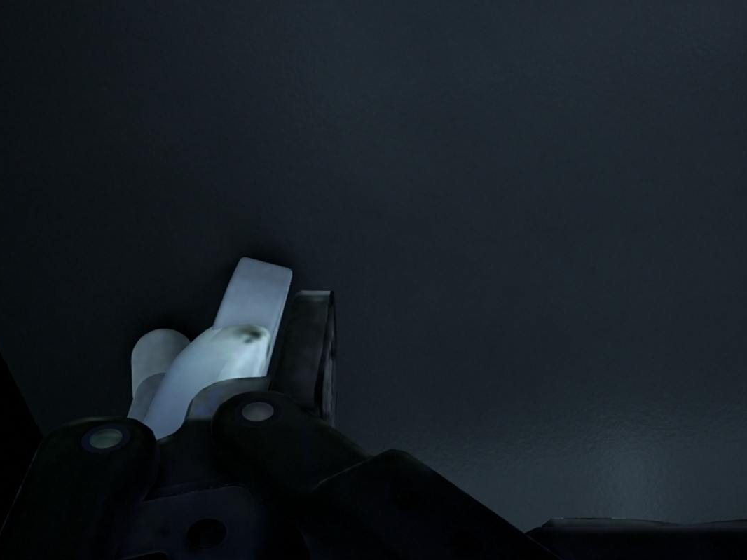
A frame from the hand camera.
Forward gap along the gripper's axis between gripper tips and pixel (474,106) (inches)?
approx. 10.0 inches

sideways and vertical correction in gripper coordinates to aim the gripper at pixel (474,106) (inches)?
0.2 inches right; 0.8 inches down

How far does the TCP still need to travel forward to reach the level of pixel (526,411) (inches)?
approx. 9.6 inches

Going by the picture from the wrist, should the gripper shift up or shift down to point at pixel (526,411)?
down

